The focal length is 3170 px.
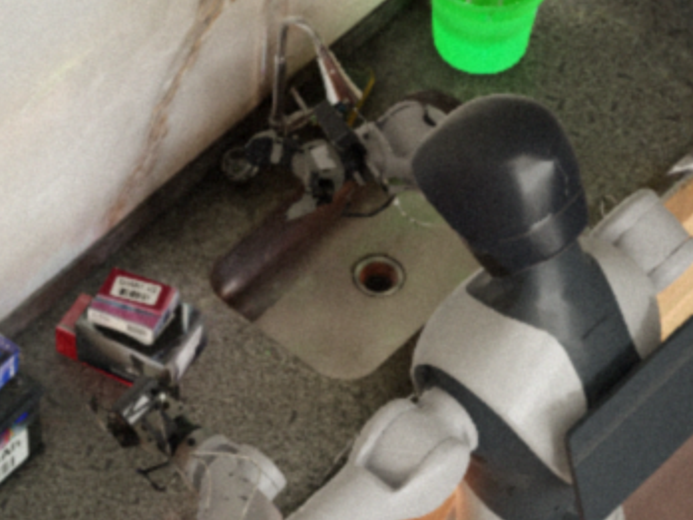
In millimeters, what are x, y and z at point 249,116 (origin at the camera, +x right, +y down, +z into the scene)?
(-146, -217, 4790)

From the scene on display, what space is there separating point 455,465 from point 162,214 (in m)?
0.913

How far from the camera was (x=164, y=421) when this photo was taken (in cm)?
423.5

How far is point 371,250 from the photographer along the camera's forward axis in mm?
4880

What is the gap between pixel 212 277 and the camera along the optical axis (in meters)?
4.707

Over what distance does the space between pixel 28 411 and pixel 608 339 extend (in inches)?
33.37

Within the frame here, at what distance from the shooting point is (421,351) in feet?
13.438

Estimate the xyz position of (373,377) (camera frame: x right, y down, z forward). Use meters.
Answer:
(0.039, 0.169, 4.569)

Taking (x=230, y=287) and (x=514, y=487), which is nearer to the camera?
(x=514, y=487)

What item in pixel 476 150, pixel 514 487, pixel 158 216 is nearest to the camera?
pixel 476 150

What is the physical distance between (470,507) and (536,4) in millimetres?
905

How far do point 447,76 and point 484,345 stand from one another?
0.993m

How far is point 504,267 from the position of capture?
3971 mm

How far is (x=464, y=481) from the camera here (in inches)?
166.57

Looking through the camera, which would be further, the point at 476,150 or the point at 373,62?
the point at 373,62

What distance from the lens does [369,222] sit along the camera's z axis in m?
4.909

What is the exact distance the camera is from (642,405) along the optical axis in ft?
13.296

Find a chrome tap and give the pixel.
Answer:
(329, 68)
